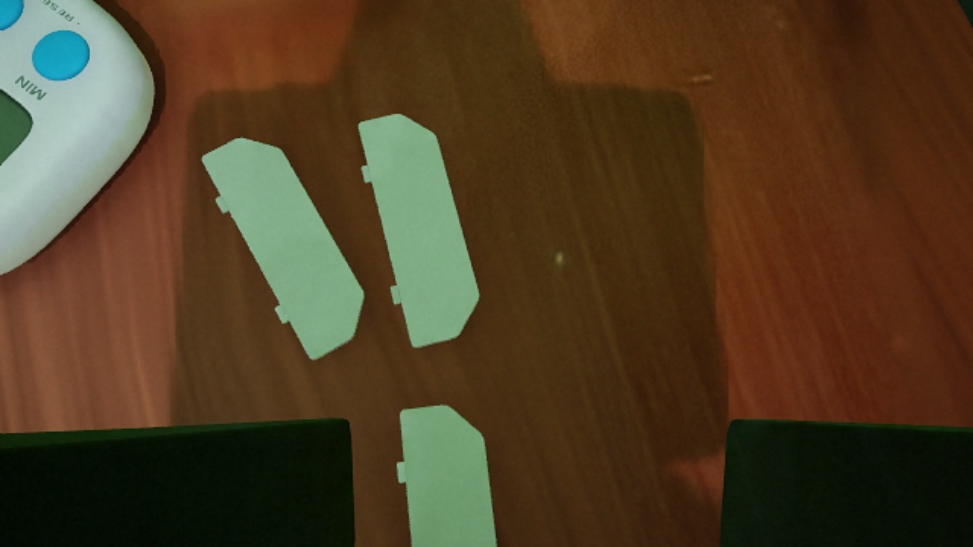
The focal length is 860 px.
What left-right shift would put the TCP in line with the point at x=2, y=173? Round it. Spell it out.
ten centimetres to the left
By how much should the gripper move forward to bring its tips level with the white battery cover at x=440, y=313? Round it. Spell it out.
ten centimetres
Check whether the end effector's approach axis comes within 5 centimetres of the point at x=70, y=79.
no
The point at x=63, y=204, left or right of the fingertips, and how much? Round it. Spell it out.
nine centimetres to the left
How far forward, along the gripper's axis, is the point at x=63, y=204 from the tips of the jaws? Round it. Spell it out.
ten centimetres
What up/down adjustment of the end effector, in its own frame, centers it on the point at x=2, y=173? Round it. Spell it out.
two centimetres up
